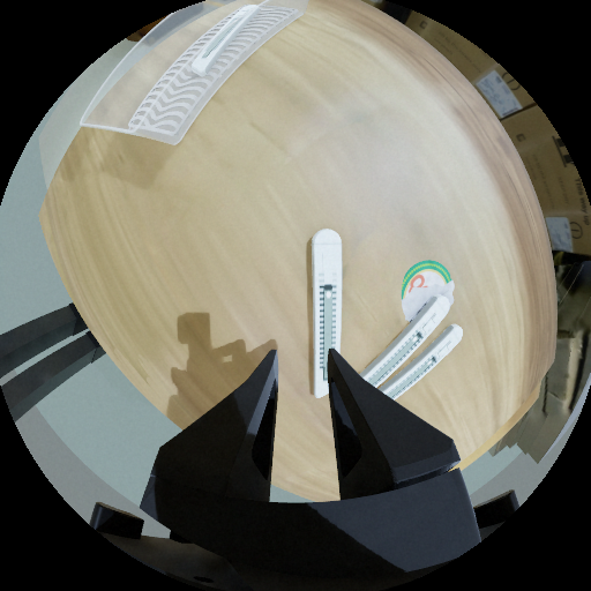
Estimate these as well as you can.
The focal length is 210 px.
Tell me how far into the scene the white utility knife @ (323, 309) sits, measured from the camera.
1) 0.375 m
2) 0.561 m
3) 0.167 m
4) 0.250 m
3
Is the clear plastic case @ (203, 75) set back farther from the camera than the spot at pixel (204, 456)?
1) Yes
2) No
1
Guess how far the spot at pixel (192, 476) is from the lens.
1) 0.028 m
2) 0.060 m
1
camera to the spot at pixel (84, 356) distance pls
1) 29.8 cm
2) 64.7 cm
1
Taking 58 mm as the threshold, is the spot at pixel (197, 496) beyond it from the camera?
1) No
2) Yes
1
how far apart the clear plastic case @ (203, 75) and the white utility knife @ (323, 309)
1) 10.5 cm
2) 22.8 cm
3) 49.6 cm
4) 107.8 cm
2
